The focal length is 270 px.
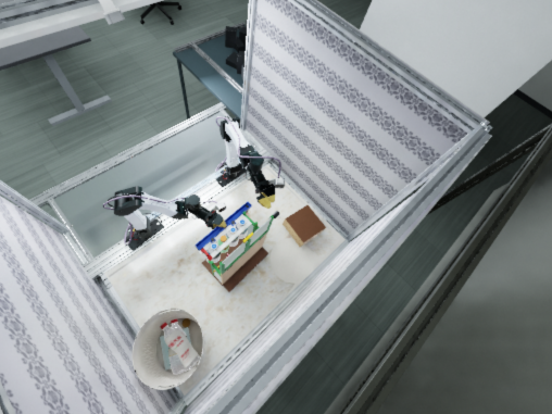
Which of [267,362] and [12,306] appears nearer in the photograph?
[267,362]

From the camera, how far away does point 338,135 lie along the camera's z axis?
4.166 ft

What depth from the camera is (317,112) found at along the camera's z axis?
1.279 meters

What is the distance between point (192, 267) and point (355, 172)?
96.7cm

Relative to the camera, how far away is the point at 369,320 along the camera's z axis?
2.231 meters

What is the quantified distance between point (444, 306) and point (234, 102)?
1.919 m

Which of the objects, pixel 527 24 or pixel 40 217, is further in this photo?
pixel 527 24

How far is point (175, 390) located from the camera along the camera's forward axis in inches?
48.98

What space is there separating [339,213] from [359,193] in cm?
25.9

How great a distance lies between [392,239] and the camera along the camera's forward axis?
58.6 centimetres

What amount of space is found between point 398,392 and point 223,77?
7.816 feet

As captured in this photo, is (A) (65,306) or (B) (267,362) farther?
(A) (65,306)

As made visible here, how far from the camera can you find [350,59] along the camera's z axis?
100.1 cm

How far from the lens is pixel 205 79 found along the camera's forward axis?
2072 millimetres

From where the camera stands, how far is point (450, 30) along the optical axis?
5.504 ft

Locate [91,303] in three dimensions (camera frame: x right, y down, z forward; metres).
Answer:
(-0.763, 0.398, 1.088)

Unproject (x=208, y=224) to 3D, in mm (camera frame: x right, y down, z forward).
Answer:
(-327, 81, 1275)
